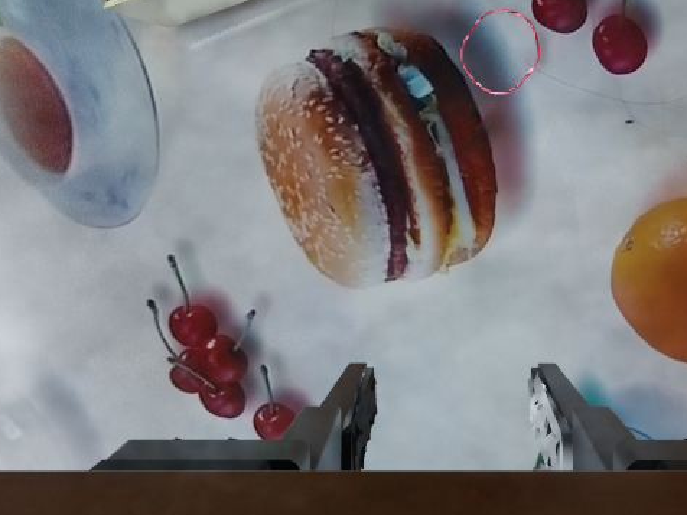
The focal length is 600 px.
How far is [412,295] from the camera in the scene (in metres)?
0.236

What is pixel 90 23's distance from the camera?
0.237m

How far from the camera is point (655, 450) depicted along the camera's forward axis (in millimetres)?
80

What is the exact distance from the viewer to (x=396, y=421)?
25.0 cm

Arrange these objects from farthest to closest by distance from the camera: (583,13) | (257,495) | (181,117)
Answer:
(181,117), (583,13), (257,495)

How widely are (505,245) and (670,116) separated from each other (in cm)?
7.8

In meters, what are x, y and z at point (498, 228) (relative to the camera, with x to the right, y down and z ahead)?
(0.061, -0.012, 0.222)

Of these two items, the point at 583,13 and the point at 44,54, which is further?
the point at 44,54

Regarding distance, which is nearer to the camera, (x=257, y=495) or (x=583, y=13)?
(x=257, y=495)

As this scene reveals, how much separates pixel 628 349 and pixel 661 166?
72mm

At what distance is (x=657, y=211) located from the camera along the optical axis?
20.7cm

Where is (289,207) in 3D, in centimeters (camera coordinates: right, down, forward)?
(-1.9, -2.1, 23.8)

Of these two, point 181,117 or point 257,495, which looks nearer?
point 257,495

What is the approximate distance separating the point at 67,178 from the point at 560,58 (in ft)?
0.645

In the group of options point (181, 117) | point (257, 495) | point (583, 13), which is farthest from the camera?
point (181, 117)

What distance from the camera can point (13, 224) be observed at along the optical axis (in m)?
0.263

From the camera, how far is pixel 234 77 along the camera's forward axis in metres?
0.230

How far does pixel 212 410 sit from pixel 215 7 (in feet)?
0.524

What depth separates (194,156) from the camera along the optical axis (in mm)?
241

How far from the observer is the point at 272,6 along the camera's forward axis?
221 mm

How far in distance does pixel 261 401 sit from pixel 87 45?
15.5 centimetres

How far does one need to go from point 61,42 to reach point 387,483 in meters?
0.230

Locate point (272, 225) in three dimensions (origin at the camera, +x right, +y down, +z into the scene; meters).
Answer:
(-0.026, -0.014, 0.241)
